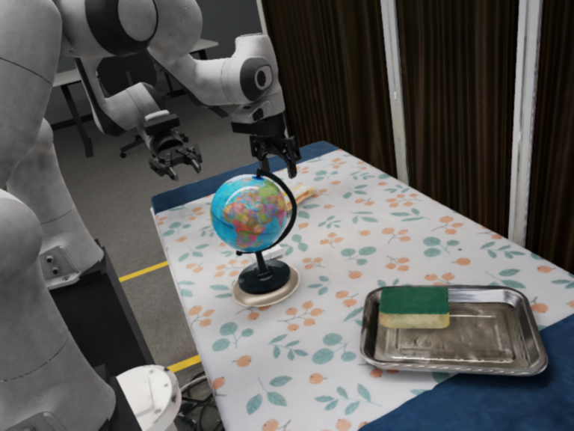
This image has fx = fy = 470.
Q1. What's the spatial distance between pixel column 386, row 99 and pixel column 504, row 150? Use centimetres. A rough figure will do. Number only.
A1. 47

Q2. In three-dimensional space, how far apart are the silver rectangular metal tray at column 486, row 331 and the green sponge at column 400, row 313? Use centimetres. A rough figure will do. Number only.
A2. 13

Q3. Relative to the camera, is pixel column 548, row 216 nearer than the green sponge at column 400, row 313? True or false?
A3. False

